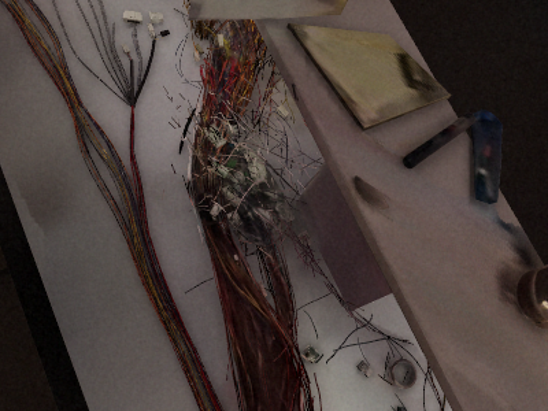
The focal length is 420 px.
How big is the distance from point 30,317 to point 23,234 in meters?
0.131

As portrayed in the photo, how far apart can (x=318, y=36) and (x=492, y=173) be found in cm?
25.3

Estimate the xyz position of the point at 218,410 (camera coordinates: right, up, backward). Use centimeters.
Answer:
(-8.5, -32.0, -63.6)

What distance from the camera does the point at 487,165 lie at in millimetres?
481

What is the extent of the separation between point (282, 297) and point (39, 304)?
37.8 centimetres

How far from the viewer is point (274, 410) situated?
2.112 feet

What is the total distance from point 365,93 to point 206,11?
0.647 ft

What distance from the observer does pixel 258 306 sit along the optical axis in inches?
27.78

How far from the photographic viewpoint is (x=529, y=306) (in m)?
0.414

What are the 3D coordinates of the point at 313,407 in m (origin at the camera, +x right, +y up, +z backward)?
(0.064, -0.328, -0.653)

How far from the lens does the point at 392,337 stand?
74.5 cm

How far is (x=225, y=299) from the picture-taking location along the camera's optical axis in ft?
2.302

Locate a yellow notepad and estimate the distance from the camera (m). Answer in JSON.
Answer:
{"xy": [355, 60], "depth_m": 0.496}

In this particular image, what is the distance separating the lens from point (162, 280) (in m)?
0.698

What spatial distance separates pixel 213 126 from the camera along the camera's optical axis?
0.807m
